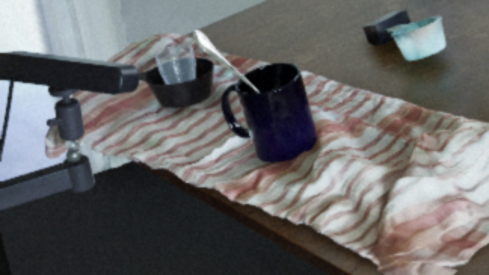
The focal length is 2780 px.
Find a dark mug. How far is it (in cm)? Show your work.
Location: (266, 120)
Edge pixels: (255, 68), (281, 161)
Size in the image = sqrt((281 - 255)^2 + (161 - 68)^2) = 97 px
Actual size ≈ 12.4 cm
Distance from the camera = focal length * actual size / size in the image = 2780 * 12.4 / 97 = 355.4 cm
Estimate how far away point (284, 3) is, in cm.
392.6
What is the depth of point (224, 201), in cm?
338.7
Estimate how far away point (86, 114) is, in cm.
368.5
